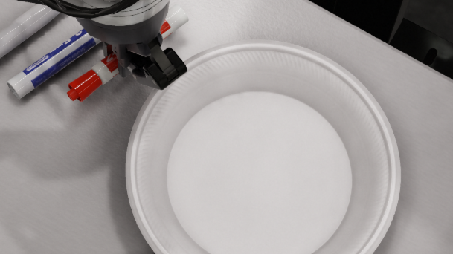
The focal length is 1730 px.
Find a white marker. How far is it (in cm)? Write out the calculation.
Position in the image: (39, 17)
Edges: (9, 24), (22, 42)
Span in the image = √((22 − 9)² + (42 − 24)²) = 22 px
True span ≈ 1.8 cm
Distance from the camera = focal length × true span / span in the image = 1730 × 1.8 / 22 = 141.5 cm
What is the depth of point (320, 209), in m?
1.43
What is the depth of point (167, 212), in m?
1.41
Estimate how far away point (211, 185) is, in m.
1.43
